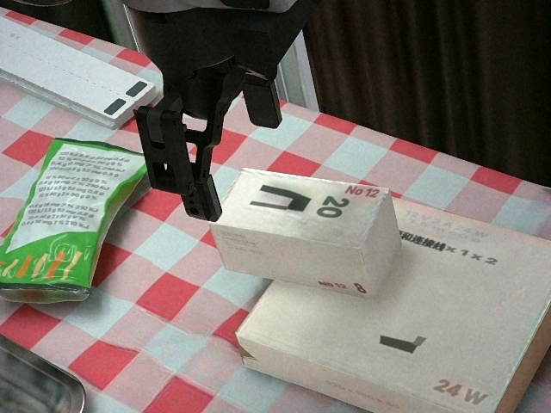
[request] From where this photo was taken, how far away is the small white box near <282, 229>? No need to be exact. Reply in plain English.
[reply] I'd say 39 inches.
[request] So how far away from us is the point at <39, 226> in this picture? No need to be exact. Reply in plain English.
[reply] Estimated at 44 inches.
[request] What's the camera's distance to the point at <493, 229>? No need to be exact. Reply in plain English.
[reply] Its depth is about 40 inches.
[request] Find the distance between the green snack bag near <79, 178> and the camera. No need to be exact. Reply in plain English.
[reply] I'd say 45 inches.
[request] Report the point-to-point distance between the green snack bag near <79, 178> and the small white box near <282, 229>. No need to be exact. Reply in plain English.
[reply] Roughly 9 inches.
